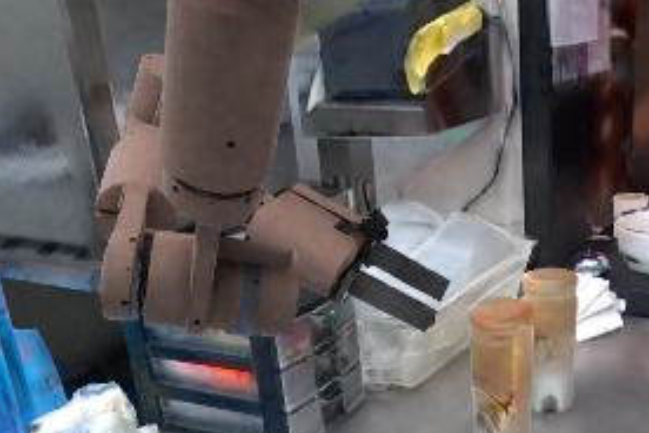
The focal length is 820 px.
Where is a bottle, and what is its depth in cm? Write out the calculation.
Pixel: (511, 380)
Edges: (470, 381), (533, 381)
Size in the image = 533 - 470 = 63 px
Physical size ≈ 6.6 cm
Depth = focal length · physical size / size in the image = 820 · 6.6 / 63 = 85.9 cm
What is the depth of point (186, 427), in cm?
98.4
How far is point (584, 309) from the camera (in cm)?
118.0
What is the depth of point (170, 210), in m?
0.676
